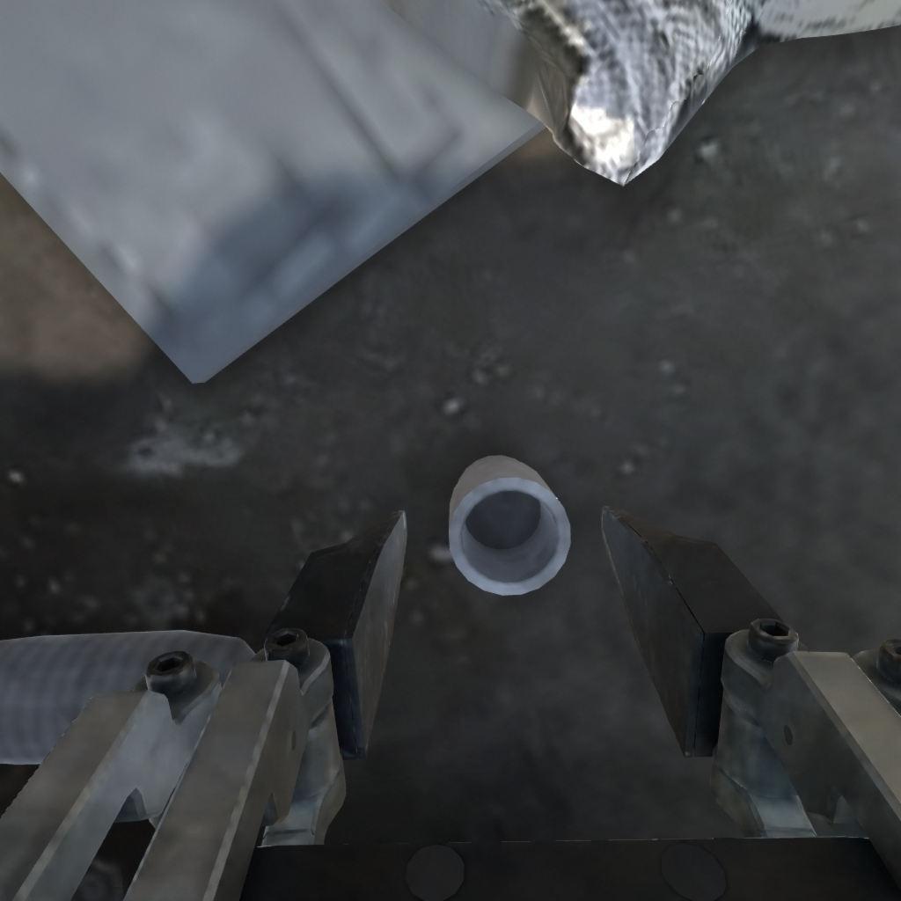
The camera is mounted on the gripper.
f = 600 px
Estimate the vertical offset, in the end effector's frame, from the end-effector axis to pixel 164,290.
0.050 meters up

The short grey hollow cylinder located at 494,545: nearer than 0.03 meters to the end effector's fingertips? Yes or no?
Yes

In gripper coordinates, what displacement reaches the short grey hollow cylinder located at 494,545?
0.001 meters to the left; 0.012 meters down; 0.011 meters forward

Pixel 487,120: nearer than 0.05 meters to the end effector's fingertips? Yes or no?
No

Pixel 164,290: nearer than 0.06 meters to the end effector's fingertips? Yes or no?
No

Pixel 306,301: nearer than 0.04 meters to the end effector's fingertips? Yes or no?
No

